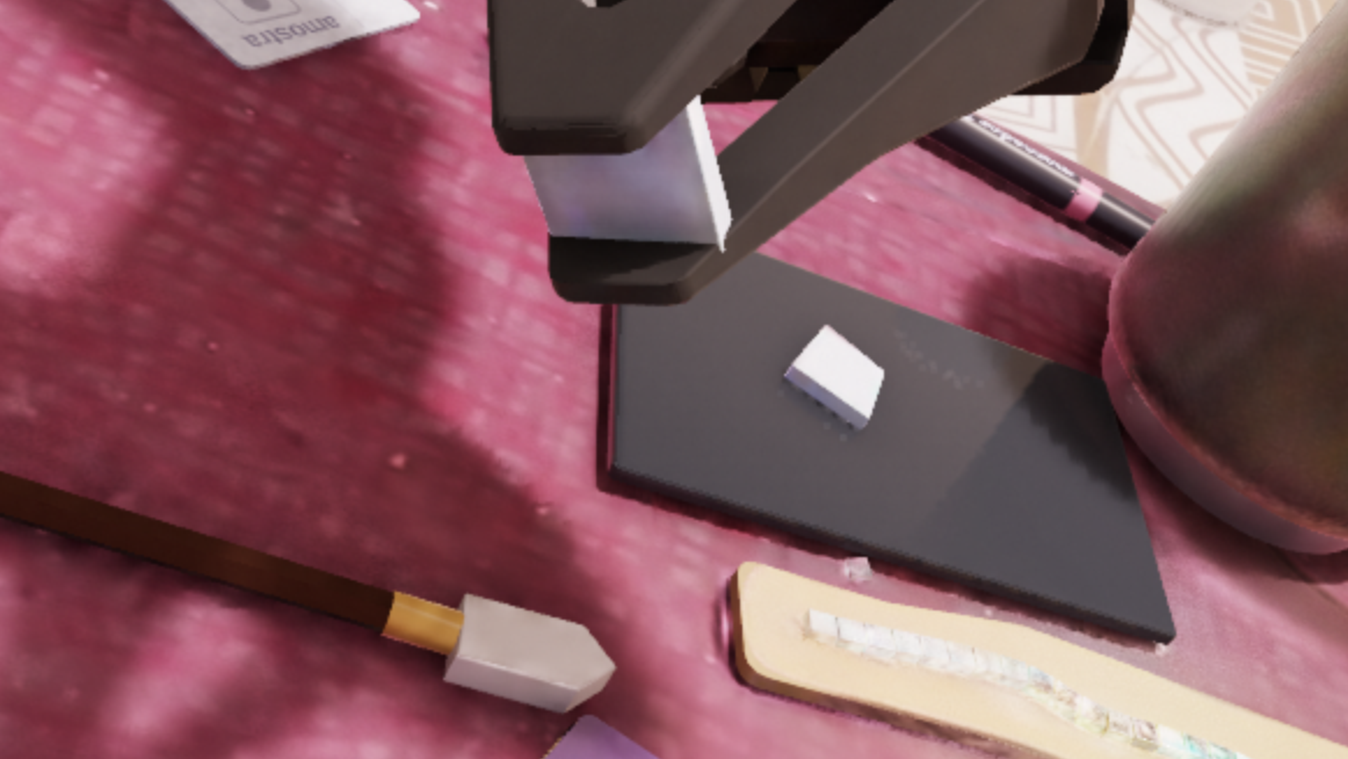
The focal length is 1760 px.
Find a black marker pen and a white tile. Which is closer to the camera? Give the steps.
Black marker pen: pixel (1022, 161), depth ≈ 44.8 cm
White tile: pixel (843, 374), depth ≈ 35.3 cm
Depths: 35.3 < 44.8
Closer to the camera: white tile
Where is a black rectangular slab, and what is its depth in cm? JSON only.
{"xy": [966, 504], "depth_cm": 34.9}
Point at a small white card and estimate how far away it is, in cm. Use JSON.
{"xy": [270, 19], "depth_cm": 36.4}
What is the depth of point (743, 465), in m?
0.328
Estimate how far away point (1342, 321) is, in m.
0.354
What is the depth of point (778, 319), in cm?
36.3
